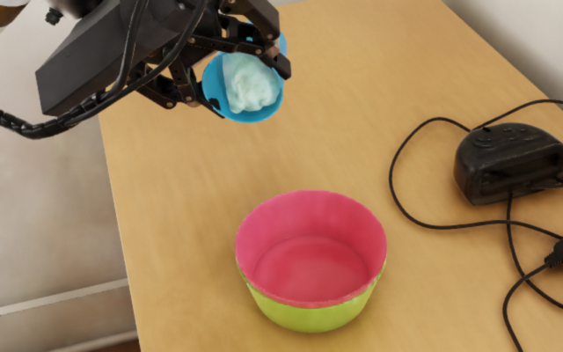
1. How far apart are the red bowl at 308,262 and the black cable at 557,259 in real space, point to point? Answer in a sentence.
As the crow flies, the red bowl at 308,262 to the black cable at 557,259 is 20.5 cm.
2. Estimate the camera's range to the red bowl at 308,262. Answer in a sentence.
The distance between the lens and the red bowl at 308,262 is 54.3 cm.
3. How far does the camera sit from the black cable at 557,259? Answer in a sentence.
Measured from the camera, the black cable at 557,259 is 52.9 cm away.
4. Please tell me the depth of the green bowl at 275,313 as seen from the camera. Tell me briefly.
The depth of the green bowl at 275,313 is 48.8 cm.
